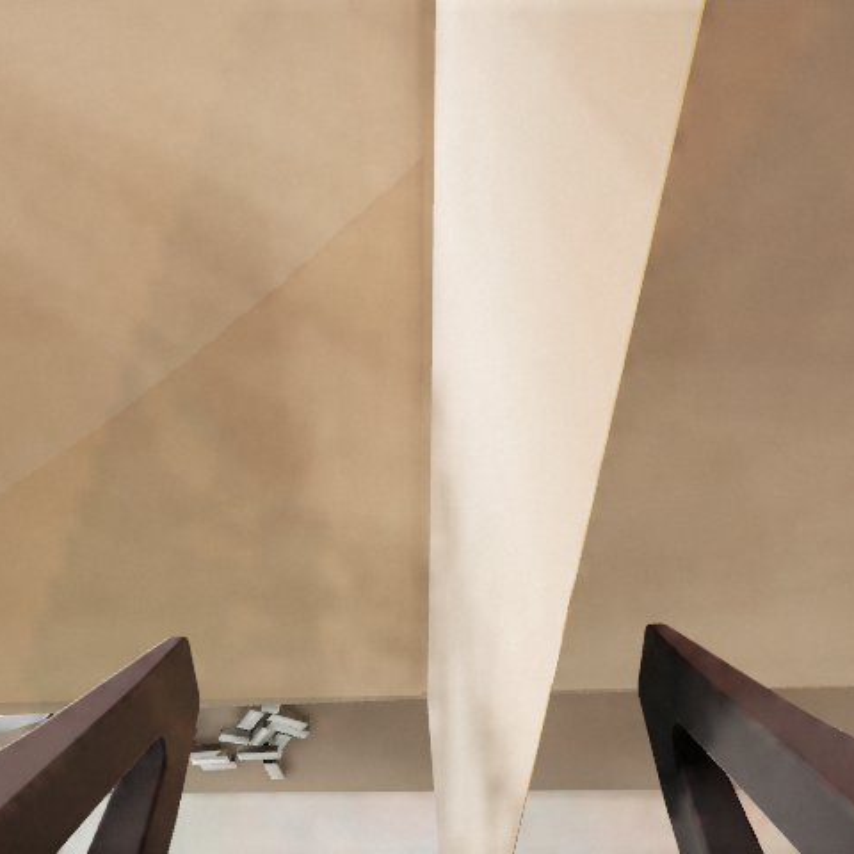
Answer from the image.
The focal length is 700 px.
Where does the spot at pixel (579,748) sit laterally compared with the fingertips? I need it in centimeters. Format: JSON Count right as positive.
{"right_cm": 11.3}

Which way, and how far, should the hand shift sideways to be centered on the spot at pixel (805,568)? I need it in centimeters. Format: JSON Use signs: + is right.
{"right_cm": 16.4}

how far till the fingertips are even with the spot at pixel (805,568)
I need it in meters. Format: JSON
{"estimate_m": 0.155}

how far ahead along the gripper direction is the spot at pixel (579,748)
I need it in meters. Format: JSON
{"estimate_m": 0.260}

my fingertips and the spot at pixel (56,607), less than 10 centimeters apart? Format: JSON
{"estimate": false}

